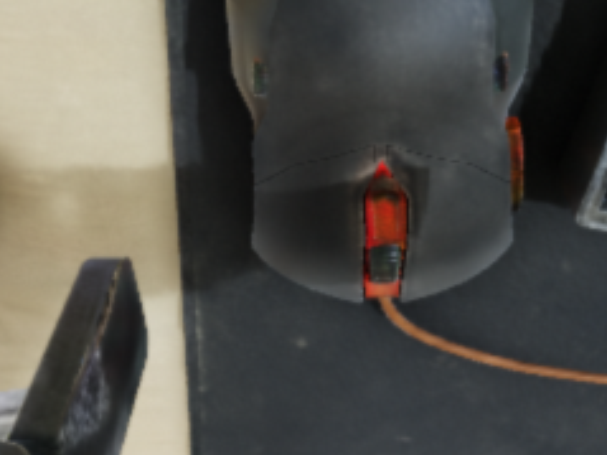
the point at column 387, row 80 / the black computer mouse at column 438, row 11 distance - 0.017 m
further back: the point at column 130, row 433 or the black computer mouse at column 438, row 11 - the point at column 130, row 433
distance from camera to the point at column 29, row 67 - 0.223 m
